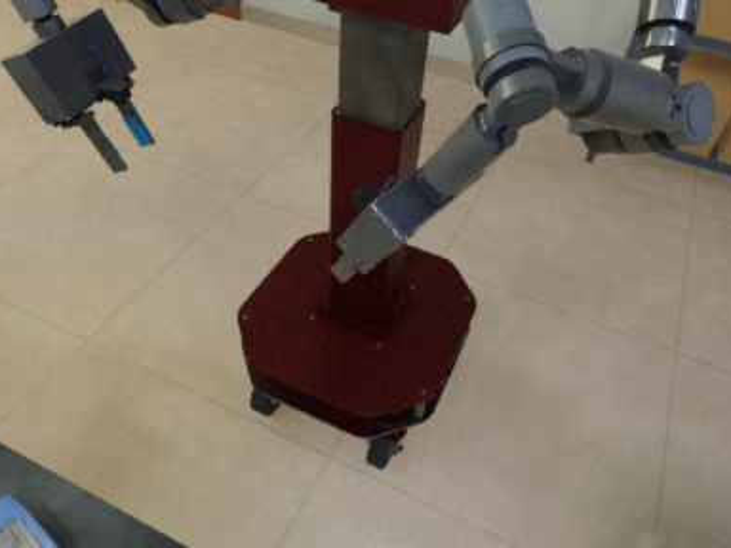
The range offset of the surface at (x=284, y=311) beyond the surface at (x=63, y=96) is 70 cm.
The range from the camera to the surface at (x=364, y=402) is 123 cm.
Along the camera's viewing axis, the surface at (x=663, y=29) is 60 cm out.
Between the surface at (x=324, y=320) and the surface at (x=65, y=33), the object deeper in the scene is the surface at (x=324, y=320).
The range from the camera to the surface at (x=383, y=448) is 137 cm.
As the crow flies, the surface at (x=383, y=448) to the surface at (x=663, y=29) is 106 cm.
